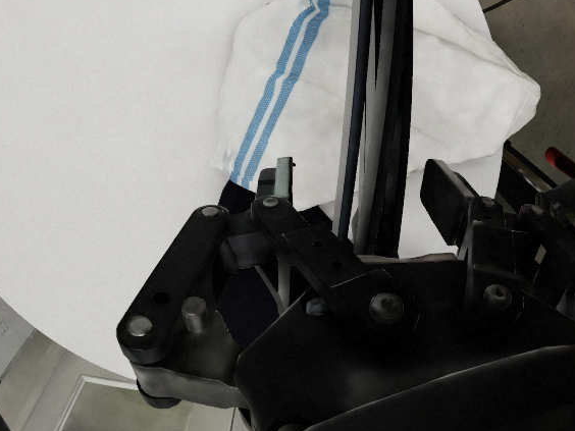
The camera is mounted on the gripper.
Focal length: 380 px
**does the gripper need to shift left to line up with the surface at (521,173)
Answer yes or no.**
no

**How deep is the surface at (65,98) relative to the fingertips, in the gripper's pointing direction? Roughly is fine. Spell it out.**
twenty-four centimetres

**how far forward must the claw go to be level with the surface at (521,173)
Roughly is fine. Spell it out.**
twenty centimetres

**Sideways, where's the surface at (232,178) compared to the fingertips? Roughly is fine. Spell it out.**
nine centimetres left

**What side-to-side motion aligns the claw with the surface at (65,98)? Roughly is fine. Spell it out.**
twenty-nine centimetres left

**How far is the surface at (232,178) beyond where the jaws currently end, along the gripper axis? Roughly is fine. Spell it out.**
nineteen centimetres

